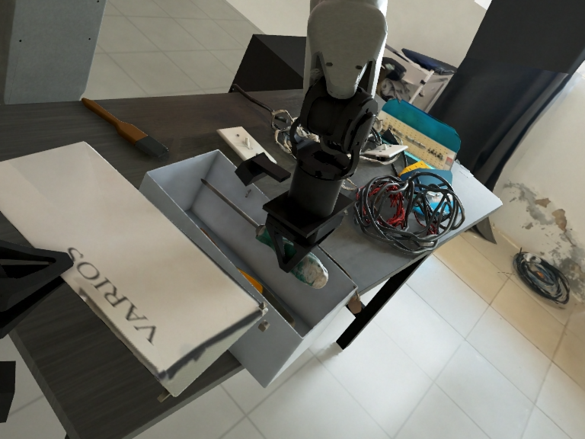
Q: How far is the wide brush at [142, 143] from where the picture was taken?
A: 87.2 centimeters.
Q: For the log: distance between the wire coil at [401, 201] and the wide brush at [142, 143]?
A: Roughly 53.1 centimeters in a straight line.
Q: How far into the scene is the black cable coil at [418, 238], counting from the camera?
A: I'd estimate 102.9 centimeters.
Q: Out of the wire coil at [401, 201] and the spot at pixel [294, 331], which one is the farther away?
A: The wire coil at [401, 201] sits farther back.
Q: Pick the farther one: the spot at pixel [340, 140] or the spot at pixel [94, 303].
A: Farther: the spot at pixel [340, 140]
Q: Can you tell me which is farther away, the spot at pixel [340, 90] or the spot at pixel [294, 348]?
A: The more distant is the spot at pixel [294, 348].
